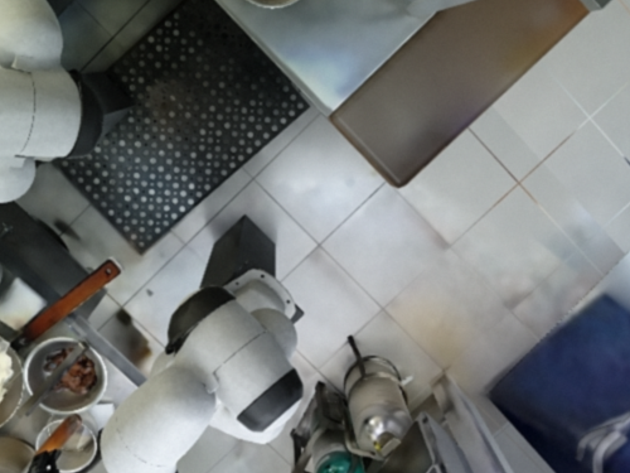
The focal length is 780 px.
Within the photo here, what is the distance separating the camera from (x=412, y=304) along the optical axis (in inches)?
102.40

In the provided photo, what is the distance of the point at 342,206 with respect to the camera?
2516 millimetres

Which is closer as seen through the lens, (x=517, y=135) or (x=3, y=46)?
(x=3, y=46)

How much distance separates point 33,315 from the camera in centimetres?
170.9

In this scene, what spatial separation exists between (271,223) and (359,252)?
0.991ft

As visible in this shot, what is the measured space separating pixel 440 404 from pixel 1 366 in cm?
134.9

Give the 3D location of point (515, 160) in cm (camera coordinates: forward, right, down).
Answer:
(251.1, 64.3, -24.2)

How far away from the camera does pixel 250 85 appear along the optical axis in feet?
7.896

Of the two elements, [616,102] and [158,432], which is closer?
[158,432]

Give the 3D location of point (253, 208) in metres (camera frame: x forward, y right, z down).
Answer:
(2.503, -0.195, -0.089)

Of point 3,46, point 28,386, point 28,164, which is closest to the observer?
point 3,46

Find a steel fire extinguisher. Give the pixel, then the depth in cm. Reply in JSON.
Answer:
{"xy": [381, 413], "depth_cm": 221.0}

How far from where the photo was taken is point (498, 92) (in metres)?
2.017

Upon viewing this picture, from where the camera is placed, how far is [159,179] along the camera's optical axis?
96.76 inches

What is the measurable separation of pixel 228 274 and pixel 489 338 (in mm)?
1141

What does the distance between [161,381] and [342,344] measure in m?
1.633

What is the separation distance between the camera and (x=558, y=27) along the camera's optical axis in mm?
1983

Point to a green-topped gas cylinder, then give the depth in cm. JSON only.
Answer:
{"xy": [328, 459], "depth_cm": 223.7}

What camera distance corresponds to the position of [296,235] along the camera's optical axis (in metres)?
2.529
